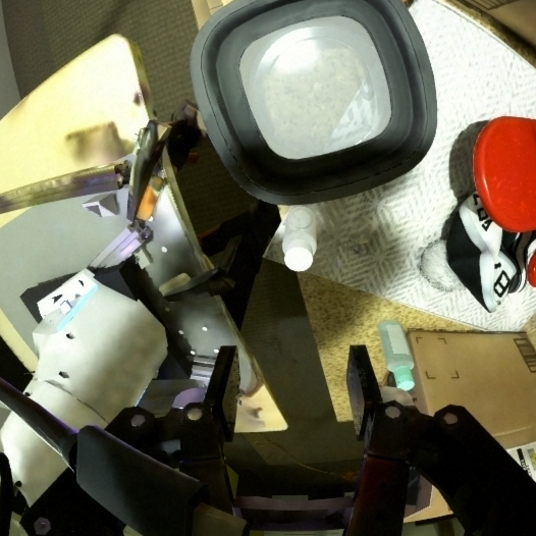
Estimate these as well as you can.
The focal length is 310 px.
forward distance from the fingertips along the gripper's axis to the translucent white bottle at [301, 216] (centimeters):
20.8
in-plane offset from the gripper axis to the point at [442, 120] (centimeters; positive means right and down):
(16.5, -13.6)
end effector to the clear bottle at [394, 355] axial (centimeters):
20.4
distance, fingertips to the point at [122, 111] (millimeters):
299
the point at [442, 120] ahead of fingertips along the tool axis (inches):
8.2
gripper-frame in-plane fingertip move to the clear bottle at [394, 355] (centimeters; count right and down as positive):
(13.5, 15.6)
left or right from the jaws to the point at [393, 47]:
right
